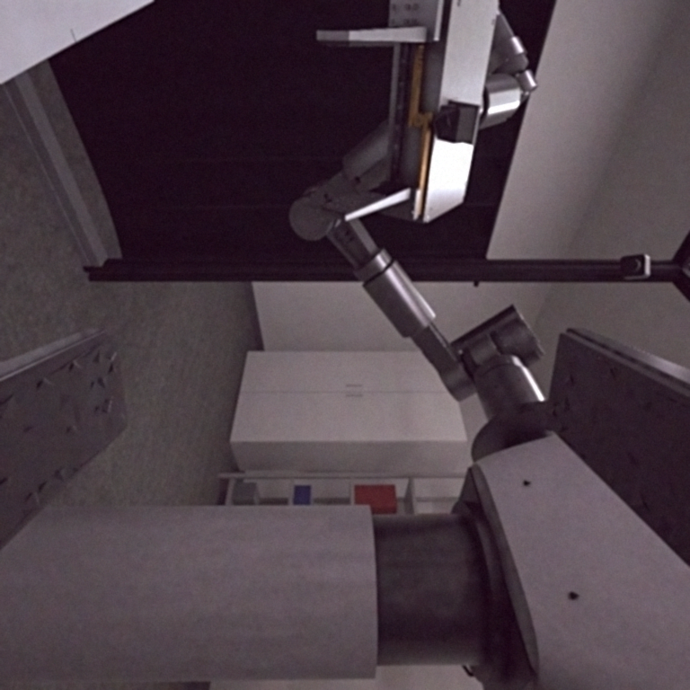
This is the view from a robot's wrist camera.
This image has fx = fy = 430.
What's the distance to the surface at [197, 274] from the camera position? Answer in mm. 1448 mm
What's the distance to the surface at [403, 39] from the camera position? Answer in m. 0.278 m
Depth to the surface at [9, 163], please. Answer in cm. 109.6 cm
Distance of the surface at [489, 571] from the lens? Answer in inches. 15.3 in
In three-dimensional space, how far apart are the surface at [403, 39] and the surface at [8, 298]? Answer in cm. 121.9 cm
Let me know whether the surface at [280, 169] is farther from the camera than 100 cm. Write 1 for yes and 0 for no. 1
